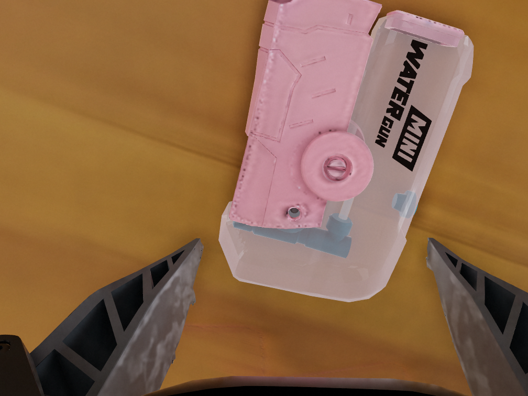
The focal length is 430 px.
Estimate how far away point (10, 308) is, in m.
0.17
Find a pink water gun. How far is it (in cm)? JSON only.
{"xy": [334, 98], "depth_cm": 12.0}
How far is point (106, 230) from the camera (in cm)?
16.3
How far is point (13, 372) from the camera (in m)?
0.08
